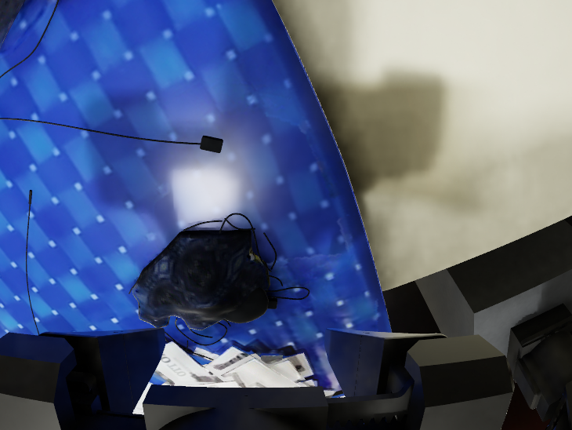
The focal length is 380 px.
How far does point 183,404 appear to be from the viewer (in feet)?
0.279

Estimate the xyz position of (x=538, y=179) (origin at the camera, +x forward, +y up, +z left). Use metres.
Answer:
(0.244, 0.030, -0.192)

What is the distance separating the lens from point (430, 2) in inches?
7.26

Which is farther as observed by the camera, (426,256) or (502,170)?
(426,256)

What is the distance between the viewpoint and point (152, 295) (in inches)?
8.66

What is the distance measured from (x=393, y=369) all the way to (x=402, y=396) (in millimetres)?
15

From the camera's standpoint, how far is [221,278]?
0.206 m

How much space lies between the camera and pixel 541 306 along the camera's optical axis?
0.277 meters

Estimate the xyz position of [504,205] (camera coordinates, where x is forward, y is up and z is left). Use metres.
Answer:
(0.253, 0.009, -0.164)

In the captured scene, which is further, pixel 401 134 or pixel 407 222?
pixel 407 222

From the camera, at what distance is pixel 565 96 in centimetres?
21.3

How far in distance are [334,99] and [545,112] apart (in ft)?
0.514

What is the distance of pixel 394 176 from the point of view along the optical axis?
0.774ft

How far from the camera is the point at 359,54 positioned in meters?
0.198

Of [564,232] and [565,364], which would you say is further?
[564,232]

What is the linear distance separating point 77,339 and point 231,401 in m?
0.066

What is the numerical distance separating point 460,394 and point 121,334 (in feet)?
0.409
